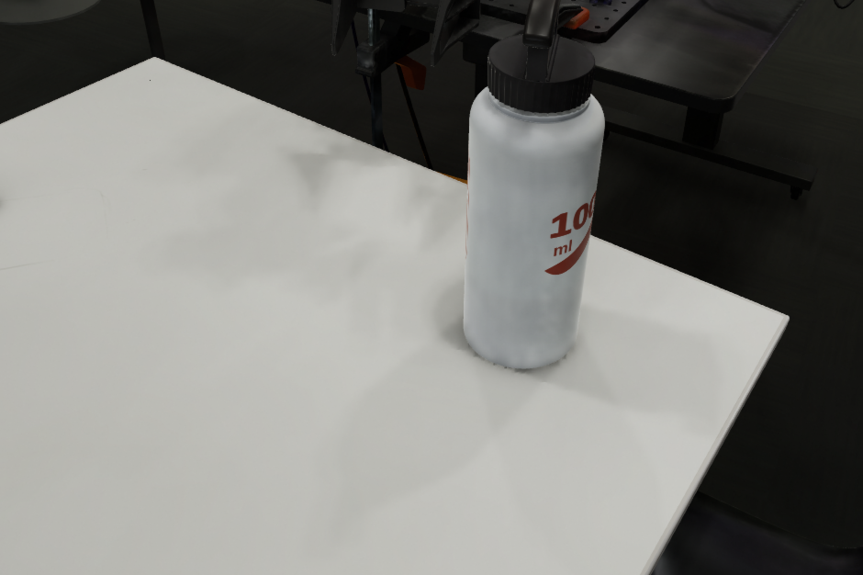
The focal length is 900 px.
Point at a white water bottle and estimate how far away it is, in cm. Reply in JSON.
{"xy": [551, 174], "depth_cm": 57.1}
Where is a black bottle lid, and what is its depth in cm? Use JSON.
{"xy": [554, 77], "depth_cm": 54.9}
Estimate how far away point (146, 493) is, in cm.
56.7
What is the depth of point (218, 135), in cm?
90.7
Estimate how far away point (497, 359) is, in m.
0.673
